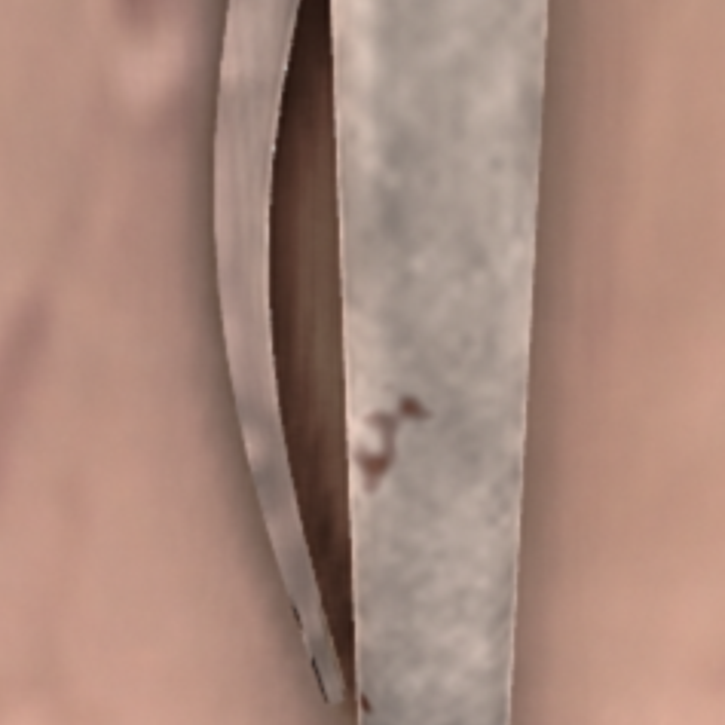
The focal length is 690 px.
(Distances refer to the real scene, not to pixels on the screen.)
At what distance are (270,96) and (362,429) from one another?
0.05 meters

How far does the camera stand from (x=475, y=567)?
3.50 inches

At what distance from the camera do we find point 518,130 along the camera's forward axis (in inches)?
3.12

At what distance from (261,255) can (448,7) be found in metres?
0.04

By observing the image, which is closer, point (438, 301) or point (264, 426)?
point (438, 301)

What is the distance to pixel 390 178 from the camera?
0.261 ft

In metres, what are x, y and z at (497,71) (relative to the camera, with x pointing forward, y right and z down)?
(0.078, 0.014, -0.030)

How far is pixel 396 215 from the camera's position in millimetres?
80

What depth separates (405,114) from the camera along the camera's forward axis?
0.08 metres

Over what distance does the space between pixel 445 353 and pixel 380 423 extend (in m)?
0.01

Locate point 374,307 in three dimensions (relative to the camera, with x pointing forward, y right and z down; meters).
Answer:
(0.082, 0.002, -0.006)

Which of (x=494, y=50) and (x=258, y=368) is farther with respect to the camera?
(x=258, y=368)

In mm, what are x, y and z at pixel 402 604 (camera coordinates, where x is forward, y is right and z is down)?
(89, 5, 33)

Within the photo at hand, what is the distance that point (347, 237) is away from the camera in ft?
0.27

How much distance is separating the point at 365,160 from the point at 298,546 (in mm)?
61

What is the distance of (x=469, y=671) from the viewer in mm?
92

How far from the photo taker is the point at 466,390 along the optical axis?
84 millimetres

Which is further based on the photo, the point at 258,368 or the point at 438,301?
the point at 258,368

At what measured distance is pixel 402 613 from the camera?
0.09m

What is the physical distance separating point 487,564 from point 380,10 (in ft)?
0.21
